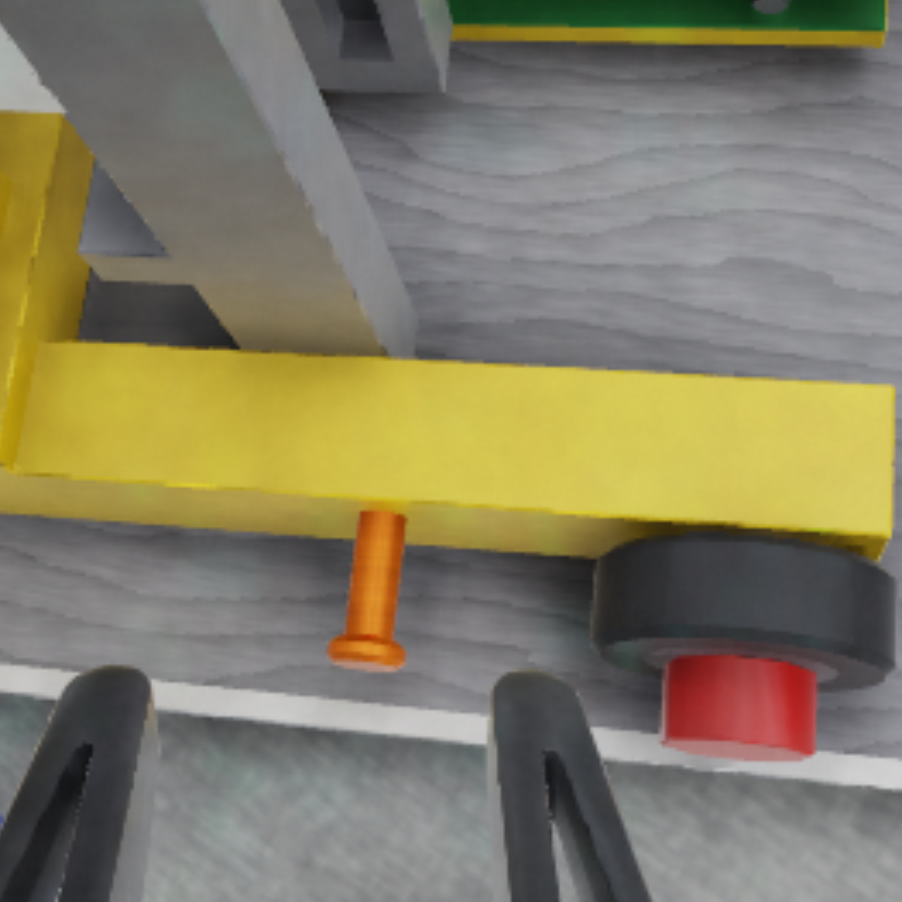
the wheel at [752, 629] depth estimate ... 5.9 inches.
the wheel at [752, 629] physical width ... 1.2 inches.
